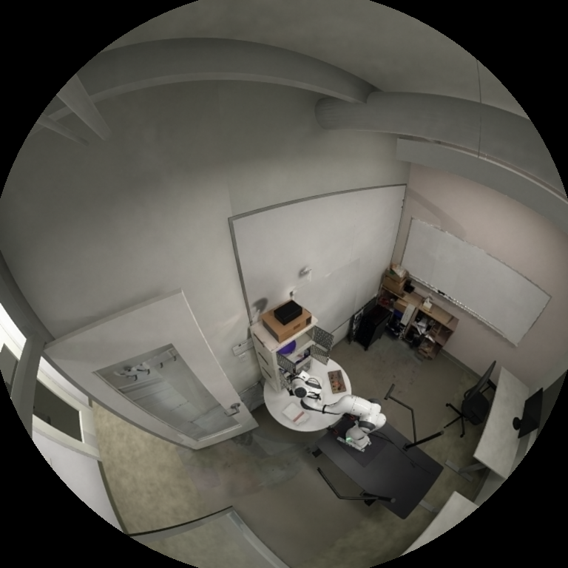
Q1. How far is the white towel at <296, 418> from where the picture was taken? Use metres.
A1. 1.651 meters

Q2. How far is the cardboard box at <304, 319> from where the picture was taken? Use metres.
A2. 1.480 meters

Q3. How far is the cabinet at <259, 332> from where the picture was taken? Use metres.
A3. 1.527 meters

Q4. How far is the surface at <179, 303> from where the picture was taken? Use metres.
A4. 0.814 meters

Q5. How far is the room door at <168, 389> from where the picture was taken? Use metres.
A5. 1.079 meters

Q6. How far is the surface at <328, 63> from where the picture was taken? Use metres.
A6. 0.498 meters

